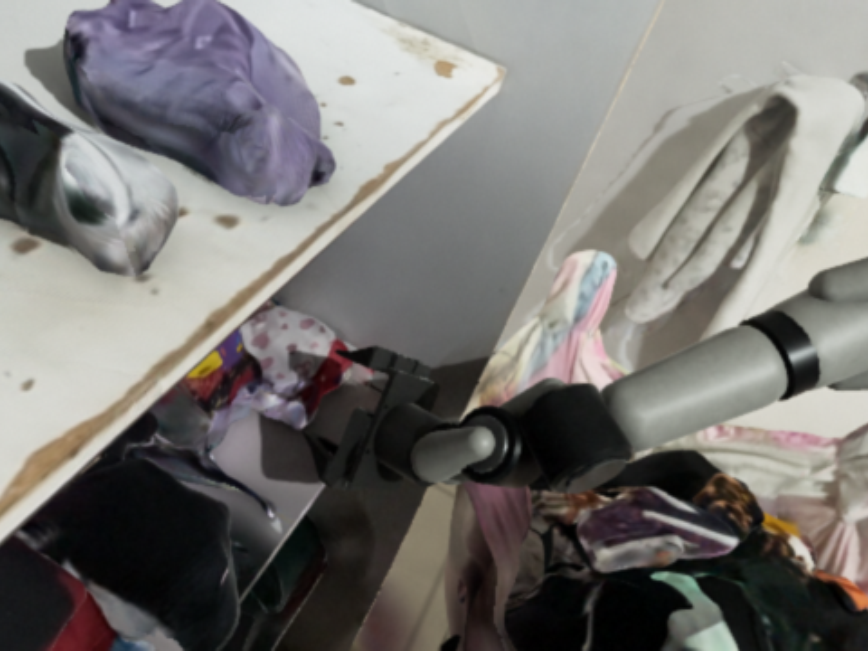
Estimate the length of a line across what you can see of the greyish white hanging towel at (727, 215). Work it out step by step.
True size ≈ 51.4 cm
Endpoints: (659, 318), (819, 78)
Apparent size = √((819 - 659)² + (318 - 78)²) = 288 px
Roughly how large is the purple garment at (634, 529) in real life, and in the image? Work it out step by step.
True size ≈ 18.7 cm
Endpoints: (580, 540), (711, 515)
Apparent size = √((711 - 580)² + (540 - 515)²) = 133 px
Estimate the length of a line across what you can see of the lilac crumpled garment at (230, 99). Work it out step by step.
True size ≈ 12.8 cm
Endpoints: (67, 24), (321, 141)
Apparent size = √((321 - 67)² + (141 - 24)²) = 280 px
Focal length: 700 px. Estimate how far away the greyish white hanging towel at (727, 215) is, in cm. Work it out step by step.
Distance from the camera = focal length × true size / apparent size = 700 × 51.4 / 288 = 124.9 cm
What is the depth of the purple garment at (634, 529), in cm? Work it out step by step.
Distance from the camera = focal length × true size / apparent size = 700 × 18.7 / 133 = 98.4 cm
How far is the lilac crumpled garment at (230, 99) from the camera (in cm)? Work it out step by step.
Distance from the camera = focal length × true size / apparent size = 700 × 12.8 / 280 = 32.0 cm
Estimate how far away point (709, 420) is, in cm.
48.7
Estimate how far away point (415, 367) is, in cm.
62.5
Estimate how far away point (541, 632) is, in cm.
86.9
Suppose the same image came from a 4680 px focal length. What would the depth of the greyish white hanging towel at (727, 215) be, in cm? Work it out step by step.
Distance from the camera = focal length × true size / apparent size = 4680 × 51.4 / 288 = 835.2 cm
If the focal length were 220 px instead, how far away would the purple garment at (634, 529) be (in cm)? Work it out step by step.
Distance from the camera = focal length × true size / apparent size = 220 × 18.7 / 133 = 30.9 cm
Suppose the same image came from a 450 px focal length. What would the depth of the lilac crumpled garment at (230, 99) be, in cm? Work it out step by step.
Distance from the camera = focal length × true size / apparent size = 450 × 12.8 / 280 = 20.6 cm
